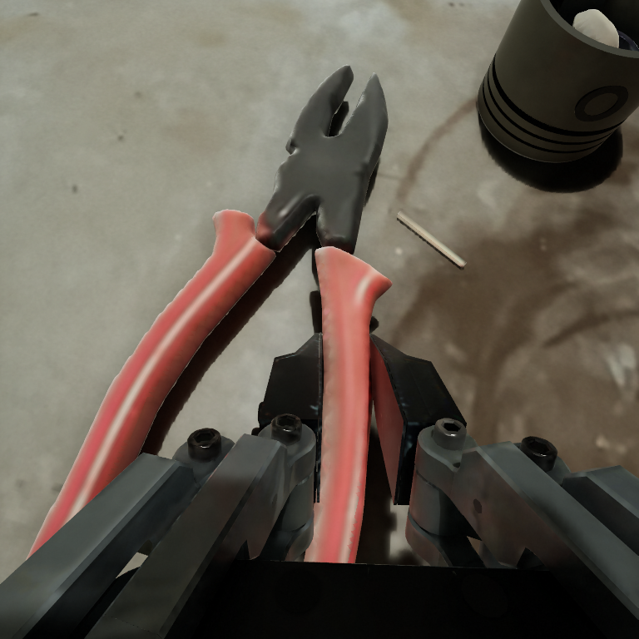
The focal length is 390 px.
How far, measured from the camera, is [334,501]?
0.100m

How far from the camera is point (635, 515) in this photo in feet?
0.146

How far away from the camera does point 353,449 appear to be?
0.346 feet

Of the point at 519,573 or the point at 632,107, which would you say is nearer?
the point at 519,573

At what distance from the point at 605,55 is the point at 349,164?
88mm

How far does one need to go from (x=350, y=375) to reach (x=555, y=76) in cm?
13.0

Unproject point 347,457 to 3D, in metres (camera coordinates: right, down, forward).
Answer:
(0.007, 0.037, 0.104)

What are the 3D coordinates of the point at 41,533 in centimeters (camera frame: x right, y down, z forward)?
(-7.6, 5.9, 10.7)

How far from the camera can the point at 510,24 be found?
154mm

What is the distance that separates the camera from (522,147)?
17.0 cm

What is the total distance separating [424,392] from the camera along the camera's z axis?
84 millimetres

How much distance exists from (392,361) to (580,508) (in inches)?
2.17

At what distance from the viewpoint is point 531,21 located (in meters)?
0.138

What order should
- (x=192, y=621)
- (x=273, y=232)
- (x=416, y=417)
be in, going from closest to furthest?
1. (x=192, y=621)
2. (x=416, y=417)
3. (x=273, y=232)

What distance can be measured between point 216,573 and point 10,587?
18 millimetres

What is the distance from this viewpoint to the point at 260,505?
50 mm

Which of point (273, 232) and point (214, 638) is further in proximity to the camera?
point (273, 232)

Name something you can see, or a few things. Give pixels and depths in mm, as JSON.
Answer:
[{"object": "red handled pliers", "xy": [128, 417], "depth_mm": 116}, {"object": "matchstick", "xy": [428, 236], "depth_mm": 159}]
